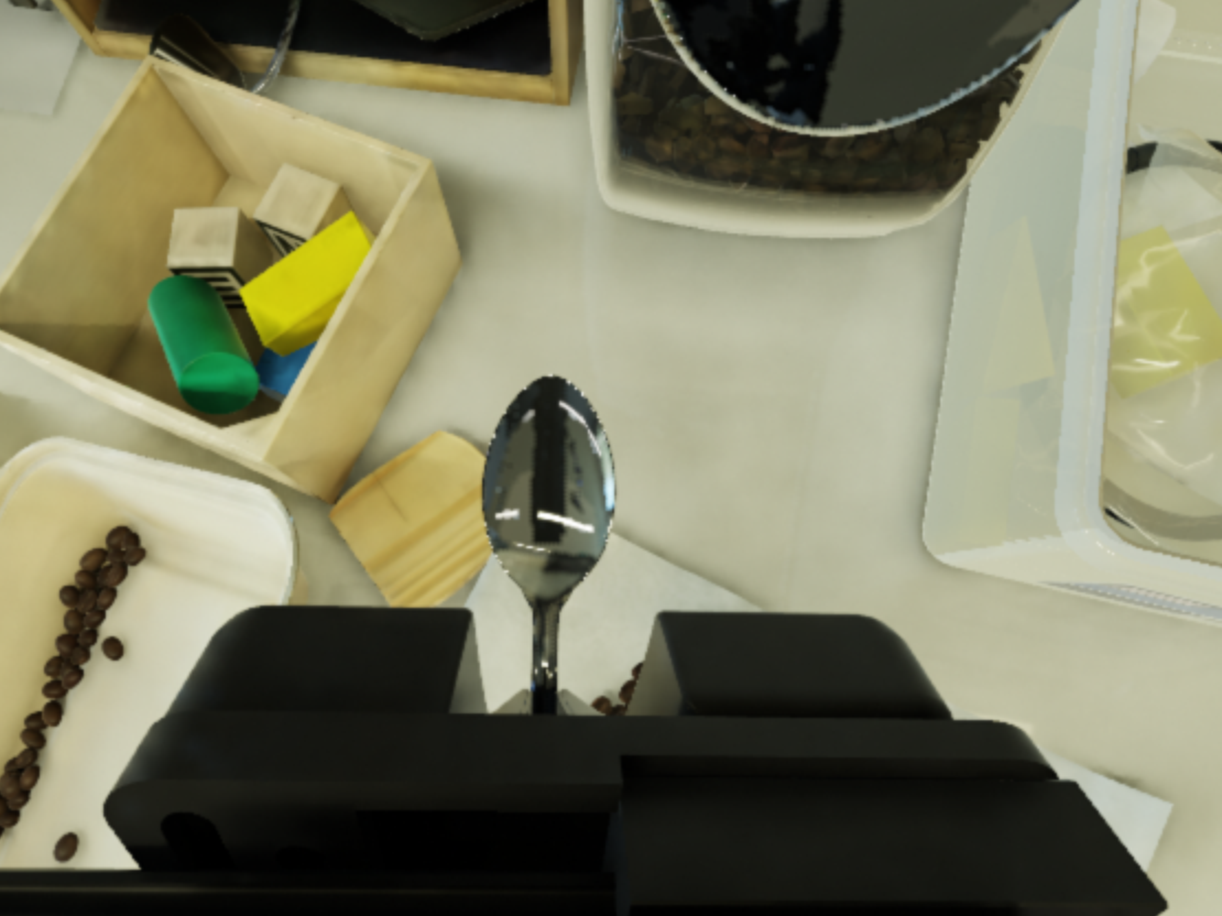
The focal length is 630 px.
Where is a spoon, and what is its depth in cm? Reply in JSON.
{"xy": [551, 419], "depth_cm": 15.8}
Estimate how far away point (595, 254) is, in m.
0.30
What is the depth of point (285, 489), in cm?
28.2
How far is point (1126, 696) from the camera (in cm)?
25.0
